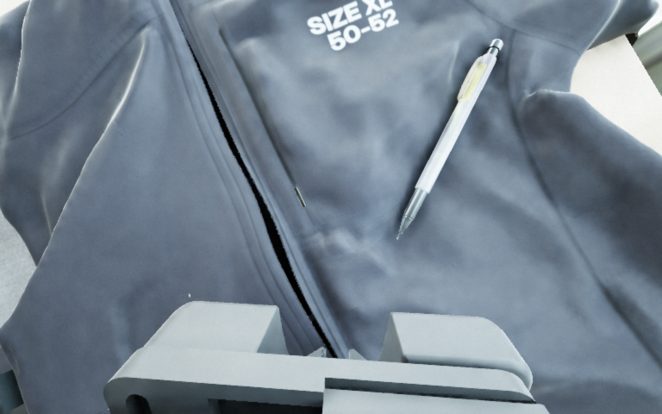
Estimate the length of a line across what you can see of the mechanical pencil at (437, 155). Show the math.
Real size ≈ 14.5 cm
Opposite edges: (396, 238), (496, 38)
Size in pixels = √((496 - 396)² + (238 - 38)²) = 224 px
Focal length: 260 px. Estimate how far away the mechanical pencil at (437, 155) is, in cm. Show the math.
Depth = focal length × real size / size in pixels = 260 × 14.5 / 224 = 16.8 cm
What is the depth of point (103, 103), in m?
0.179
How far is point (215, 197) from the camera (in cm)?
16.7
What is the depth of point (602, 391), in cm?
14.6
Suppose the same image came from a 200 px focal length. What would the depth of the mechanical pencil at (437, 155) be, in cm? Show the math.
Depth = focal length × real size / size in pixels = 200 × 14.5 / 224 = 12.9 cm
